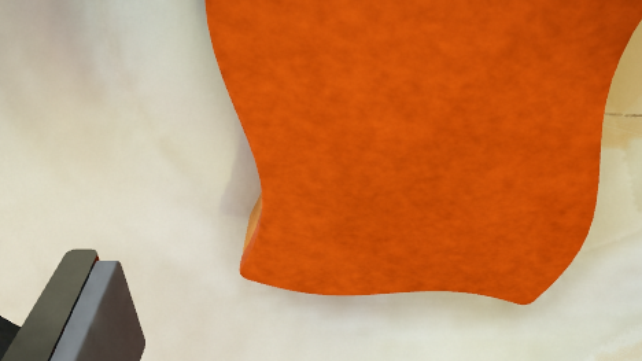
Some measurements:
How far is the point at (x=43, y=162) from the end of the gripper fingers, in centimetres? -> about 10.9 cm
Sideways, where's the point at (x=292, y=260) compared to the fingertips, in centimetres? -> 3.3 cm to the left
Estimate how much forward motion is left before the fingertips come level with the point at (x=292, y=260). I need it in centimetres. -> about 5.5 cm
